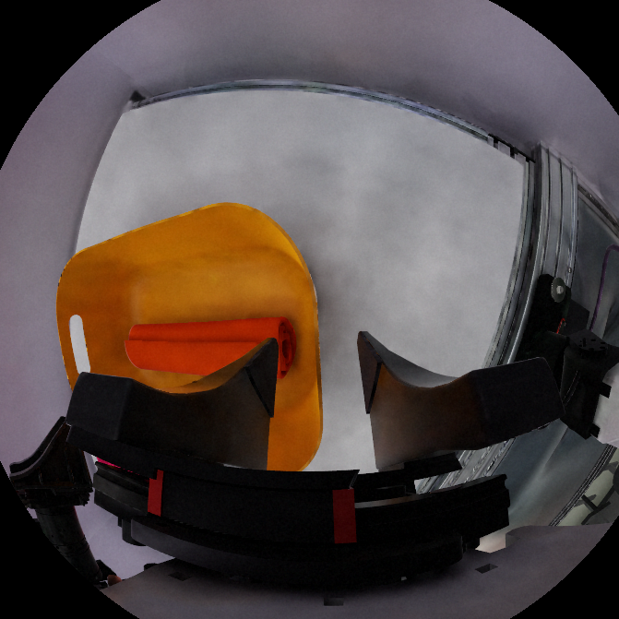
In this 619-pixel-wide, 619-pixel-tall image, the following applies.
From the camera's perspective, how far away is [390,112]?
0.731 ft

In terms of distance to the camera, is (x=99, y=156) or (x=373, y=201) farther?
(x=99, y=156)

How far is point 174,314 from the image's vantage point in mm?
290

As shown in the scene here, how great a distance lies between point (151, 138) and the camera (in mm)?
275

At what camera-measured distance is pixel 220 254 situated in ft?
0.84

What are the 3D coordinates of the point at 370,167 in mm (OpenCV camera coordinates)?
(66, -160, 237)

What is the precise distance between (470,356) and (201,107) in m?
0.51

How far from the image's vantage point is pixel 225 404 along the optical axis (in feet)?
0.25

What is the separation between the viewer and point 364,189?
0.24 m

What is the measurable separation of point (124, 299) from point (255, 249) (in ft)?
0.71

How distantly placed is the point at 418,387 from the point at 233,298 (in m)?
0.25

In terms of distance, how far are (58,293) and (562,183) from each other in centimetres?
69.0

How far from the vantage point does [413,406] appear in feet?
0.19

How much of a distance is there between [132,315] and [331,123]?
0.37m

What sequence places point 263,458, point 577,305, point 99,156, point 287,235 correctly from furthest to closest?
point 99,156
point 577,305
point 287,235
point 263,458

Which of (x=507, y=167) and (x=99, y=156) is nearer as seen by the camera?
(x=507, y=167)

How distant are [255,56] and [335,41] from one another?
135 mm

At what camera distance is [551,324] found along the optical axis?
206 mm

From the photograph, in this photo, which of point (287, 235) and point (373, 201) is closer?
point (287, 235)

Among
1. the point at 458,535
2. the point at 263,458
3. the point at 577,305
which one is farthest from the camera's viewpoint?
the point at 577,305

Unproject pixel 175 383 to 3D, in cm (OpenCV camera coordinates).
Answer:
(-19.0, 10.2, 30.0)

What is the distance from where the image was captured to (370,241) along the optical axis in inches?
9.70

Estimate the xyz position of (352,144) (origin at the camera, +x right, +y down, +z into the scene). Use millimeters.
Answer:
(47, -192, 236)
